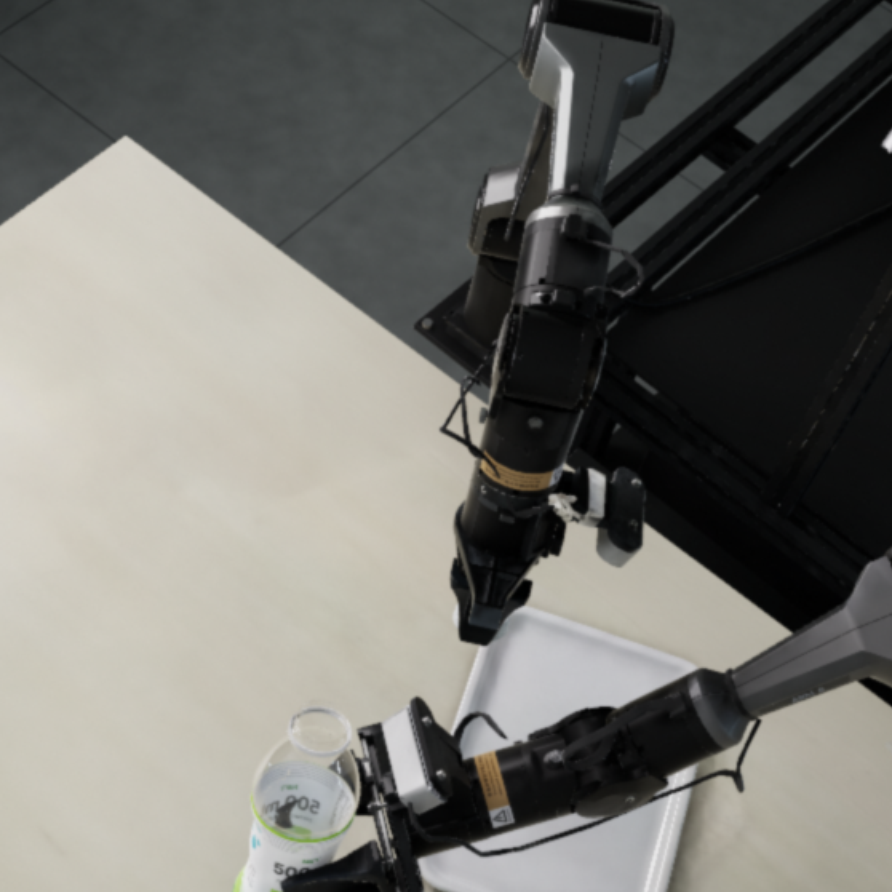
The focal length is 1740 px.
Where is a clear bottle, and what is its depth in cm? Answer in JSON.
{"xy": [322, 784], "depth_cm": 112.3}
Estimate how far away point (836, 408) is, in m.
1.43
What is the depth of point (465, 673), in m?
1.43
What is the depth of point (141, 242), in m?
1.61
